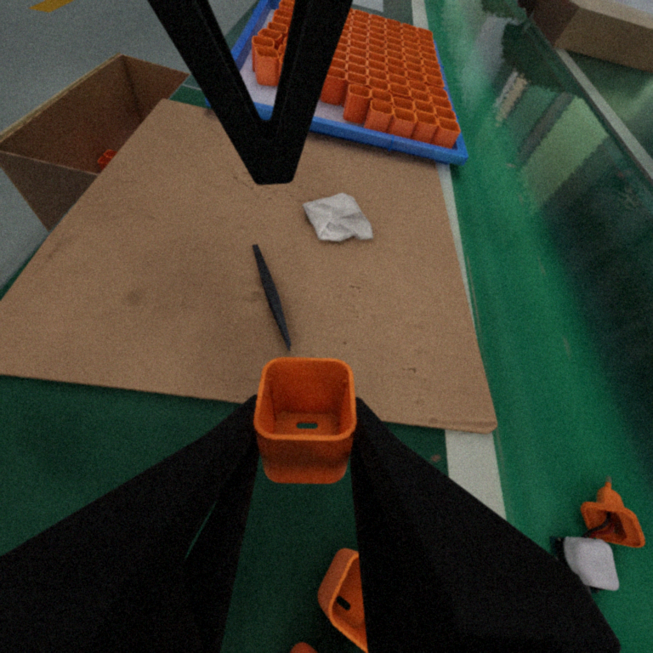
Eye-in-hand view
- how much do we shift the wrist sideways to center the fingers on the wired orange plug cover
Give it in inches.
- right 7.9 in
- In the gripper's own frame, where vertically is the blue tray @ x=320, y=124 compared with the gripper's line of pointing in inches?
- up 5.2 in
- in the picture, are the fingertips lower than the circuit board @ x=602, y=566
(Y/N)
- N
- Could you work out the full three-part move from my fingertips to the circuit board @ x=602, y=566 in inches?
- right 7.1 in; down 5.7 in; forward 0.7 in
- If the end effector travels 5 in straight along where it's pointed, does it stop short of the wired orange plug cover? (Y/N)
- N
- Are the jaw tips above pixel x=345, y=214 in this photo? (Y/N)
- N
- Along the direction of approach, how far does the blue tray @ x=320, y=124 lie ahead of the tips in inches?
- 15.5 in
